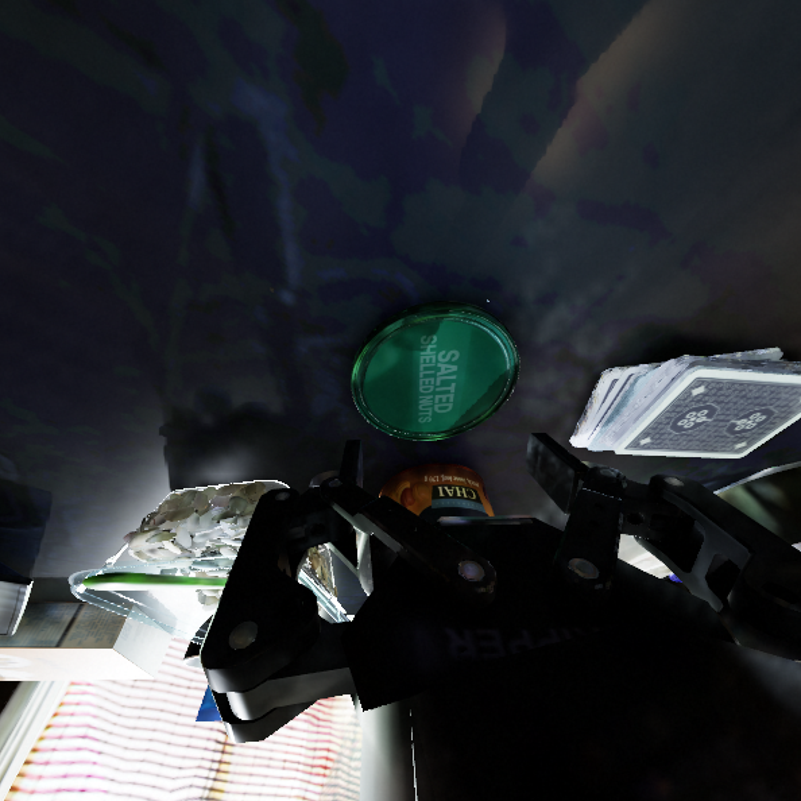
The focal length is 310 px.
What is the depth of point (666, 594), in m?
0.07
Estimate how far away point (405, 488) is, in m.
0.21
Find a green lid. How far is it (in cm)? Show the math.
Location: (455, 371)
Opposite edges: (350, 370), (519, 370)
Size in pixels = 519 - 350 = 169 px
Physical size: about 8.6 cm
Depth = focal length * physical size / size in pixels = 310 * 8.6 / 169 = 15.8 cm
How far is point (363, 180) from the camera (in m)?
0.11
